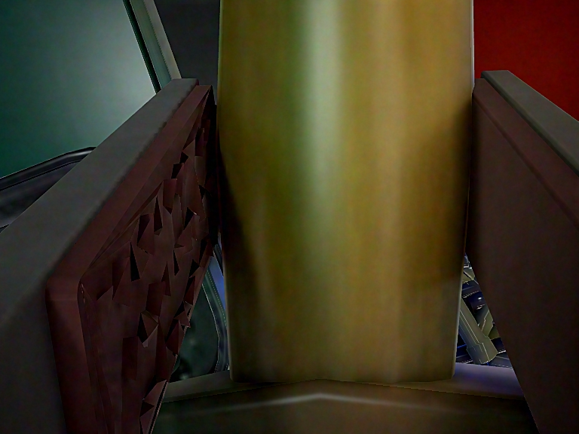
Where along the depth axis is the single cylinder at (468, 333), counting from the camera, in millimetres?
In this image, the depth of the single cylinder at (468, 333) is roughly 425 millimetres.
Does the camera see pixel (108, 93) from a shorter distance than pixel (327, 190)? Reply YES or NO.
NO
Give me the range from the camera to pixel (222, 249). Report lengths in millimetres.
In this image, the depth of pixel (222, 249) is roughly 84 millimetres.
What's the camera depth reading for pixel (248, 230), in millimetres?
Pixel (248, 230) sits 78 millimetres from the camera.
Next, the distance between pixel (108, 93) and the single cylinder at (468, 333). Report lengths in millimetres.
Taking depth into account, pixel (108, 93) and the single cylinder at (468, 333) are 283 millimetres apart.
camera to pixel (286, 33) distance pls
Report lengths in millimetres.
In camera coordinates, pixel (286, 33) has a depth of 76 millimetres.
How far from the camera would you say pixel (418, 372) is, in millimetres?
From where the picture was taken, pixel (418, 372) is about 76 millimetres away.
